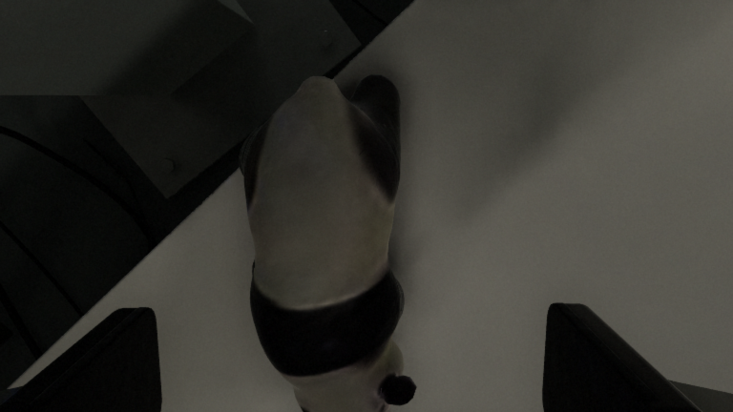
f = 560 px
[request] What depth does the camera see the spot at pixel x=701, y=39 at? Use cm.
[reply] 14.2 centimetres
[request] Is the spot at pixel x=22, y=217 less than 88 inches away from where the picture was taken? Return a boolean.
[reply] True
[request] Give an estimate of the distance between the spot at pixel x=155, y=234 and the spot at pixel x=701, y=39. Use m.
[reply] 0.908 metres
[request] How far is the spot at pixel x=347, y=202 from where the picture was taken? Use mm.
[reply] 108 millimetres
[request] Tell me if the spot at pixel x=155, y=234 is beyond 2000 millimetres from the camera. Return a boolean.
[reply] False
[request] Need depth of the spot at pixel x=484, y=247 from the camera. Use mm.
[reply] 153 millimetres
